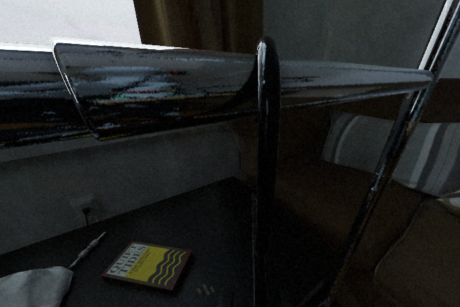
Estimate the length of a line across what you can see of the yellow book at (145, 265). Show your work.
Real size ≈ 11.3 cm
Opposite edges: (141, 288), (151, 243)
Size in pixels = √((151 - 141)² + (288 - 243)²) = 46 px
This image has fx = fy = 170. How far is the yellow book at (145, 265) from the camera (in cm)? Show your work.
Depth = focal length · real size / size in pixels = 170 · 11.3 / 46 = 41.8 cm
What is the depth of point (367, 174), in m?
0.851
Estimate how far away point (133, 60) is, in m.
0.035
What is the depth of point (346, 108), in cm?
104.6
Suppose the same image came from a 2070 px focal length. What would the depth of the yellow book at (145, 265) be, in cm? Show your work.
Depth = focal length · real size / size in pixels = 2070 · 11.3 / 46 = 508.5 cm
